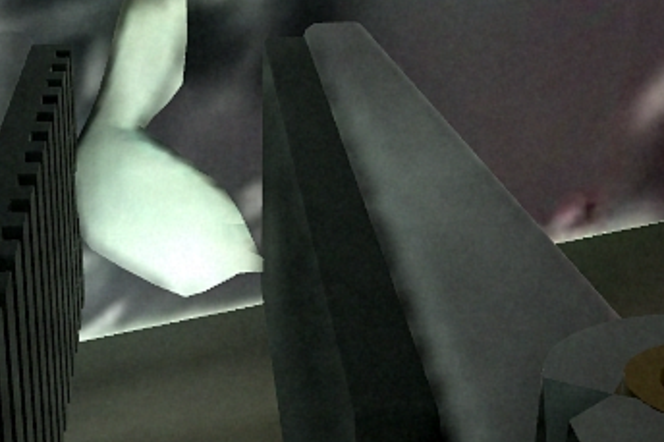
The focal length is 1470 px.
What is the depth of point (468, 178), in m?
0.07
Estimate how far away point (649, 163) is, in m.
0.13
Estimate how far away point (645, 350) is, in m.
0.04
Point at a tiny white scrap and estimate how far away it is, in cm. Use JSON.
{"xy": [170, 195], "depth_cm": 10.9}
